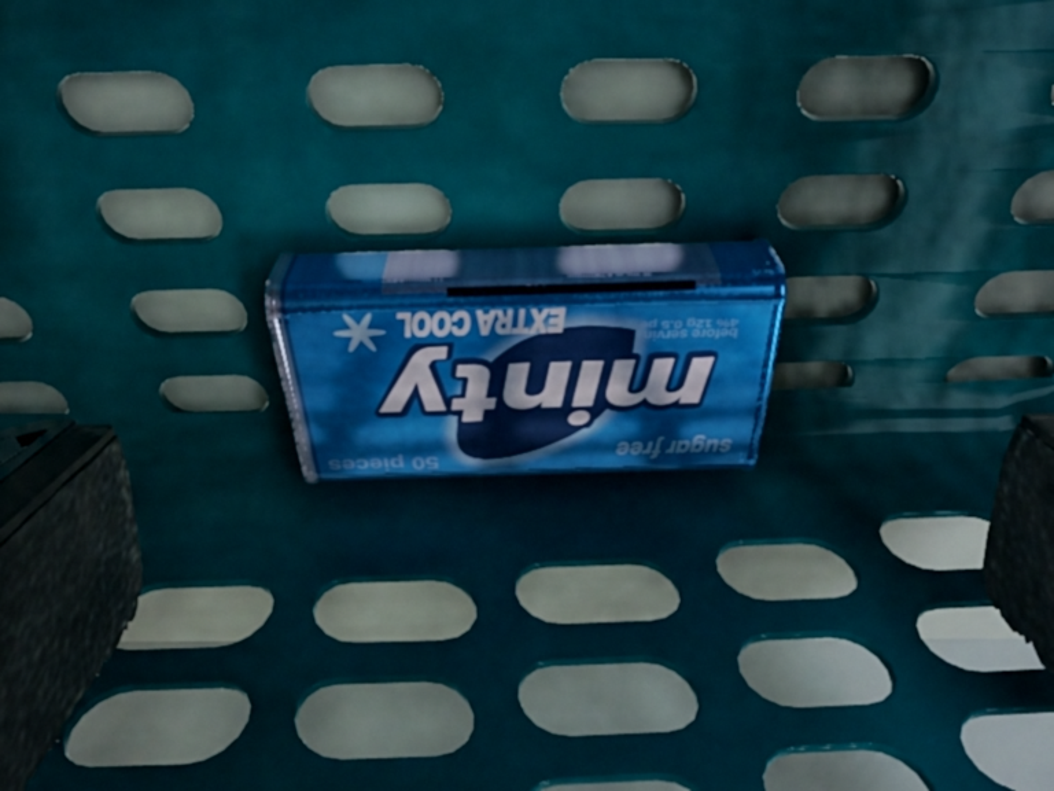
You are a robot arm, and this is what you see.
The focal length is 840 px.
Is the blue mint tin seen at column 515, row 387's width under 2 centimetres?
No
Measure the blue mint tin seen at column 515, row 387 for me, longest side. Report lengths in cm. Round it. Write numbers in words.
Eight centimetres
Along the viewing direction, how far away is the blue mint tin seen at column 515, row 387 (cm)? Round it. Write numbers in words.
Thirteen centimetres
